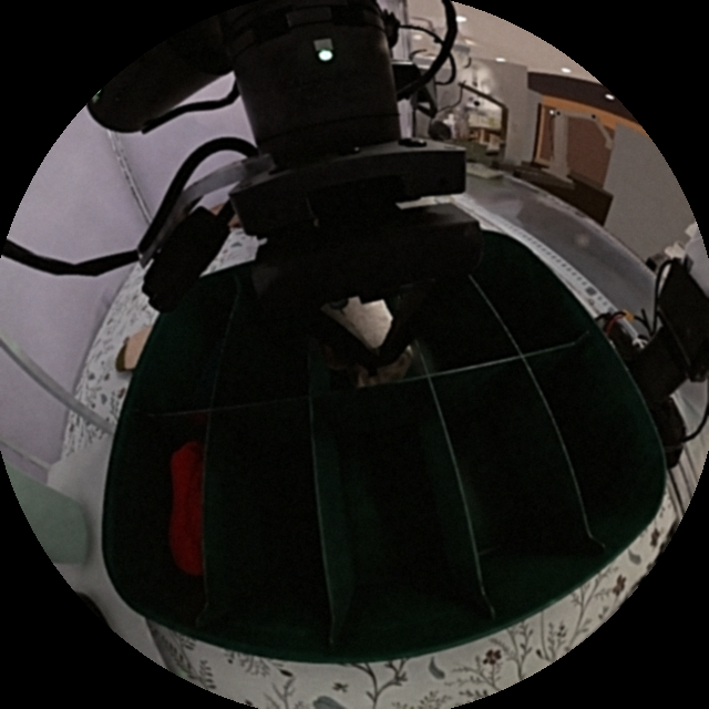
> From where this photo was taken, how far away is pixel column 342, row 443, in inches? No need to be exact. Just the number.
7
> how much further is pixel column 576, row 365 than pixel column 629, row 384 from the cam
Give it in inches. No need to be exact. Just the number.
2
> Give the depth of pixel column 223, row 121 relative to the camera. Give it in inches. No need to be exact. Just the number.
19
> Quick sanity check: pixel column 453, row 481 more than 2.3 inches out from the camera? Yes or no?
Yes.
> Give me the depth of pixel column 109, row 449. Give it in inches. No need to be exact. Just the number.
6
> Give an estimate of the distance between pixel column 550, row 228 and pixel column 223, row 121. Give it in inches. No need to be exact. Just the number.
38
